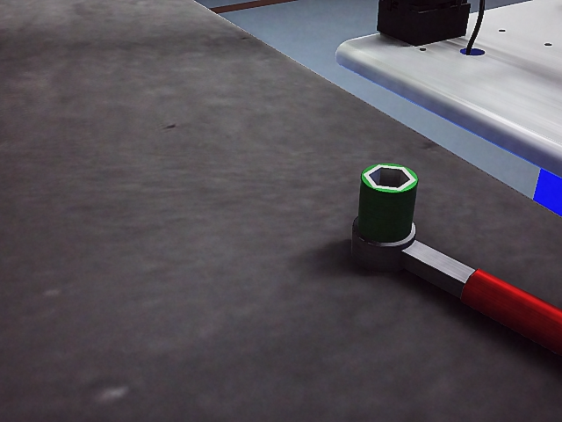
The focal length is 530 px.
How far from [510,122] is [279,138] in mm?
141

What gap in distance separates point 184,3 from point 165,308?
475mm

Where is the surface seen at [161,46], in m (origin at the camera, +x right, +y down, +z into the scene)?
(-0.106, -0.146, 0.471)

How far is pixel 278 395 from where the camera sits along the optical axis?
0.172 meters

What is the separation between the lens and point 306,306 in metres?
0.204

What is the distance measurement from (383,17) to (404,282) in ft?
1.080

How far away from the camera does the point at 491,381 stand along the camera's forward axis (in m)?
0.173

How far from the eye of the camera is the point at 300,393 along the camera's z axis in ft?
0.564

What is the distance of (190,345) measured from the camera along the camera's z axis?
0.621ft

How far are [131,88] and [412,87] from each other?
0.205 m

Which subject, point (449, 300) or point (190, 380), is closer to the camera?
point (190, 380)

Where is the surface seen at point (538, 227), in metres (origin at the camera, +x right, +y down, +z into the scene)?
(0.117, 0.007, 0.240)

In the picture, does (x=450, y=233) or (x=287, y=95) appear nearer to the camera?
(x=450, y=233)

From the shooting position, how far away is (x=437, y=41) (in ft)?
1.487

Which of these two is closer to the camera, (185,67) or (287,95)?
(287,95)

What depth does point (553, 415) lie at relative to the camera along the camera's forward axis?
163 millimetres

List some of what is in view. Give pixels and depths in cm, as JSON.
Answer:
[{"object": "ratchet", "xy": [471, 288], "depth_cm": 19.3}, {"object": "socket", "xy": [383, 200], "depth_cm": 20.0}]

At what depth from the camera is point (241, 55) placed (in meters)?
0.444
